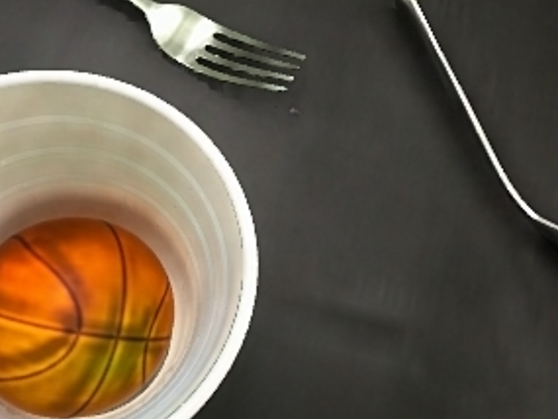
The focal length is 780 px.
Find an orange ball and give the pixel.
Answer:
[47, 298]

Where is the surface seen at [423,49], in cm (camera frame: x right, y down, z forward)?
(6.4, -7.1, 34.4)

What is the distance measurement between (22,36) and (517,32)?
0.719 ft

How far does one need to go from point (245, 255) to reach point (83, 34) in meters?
0.176

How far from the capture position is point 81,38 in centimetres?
32.5

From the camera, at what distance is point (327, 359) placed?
0.992 ft

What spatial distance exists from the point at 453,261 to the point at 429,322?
0.028m

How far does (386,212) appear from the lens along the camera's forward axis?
32.4 centimetres

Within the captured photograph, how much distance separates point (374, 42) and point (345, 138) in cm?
4.9

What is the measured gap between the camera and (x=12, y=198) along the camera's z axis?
0.787 feet

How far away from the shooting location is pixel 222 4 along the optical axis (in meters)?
0.340

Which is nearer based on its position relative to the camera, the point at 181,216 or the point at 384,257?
the point at 181,216

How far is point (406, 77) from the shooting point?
0.344m

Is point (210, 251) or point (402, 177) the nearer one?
point (210, 251)

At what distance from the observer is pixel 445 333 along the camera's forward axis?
0.312 metres

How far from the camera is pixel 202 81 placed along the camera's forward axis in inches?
12.92

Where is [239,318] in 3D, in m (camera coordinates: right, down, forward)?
(-0.009, 0.025, 0.184)

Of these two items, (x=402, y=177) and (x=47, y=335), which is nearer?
(x=47, y=335)
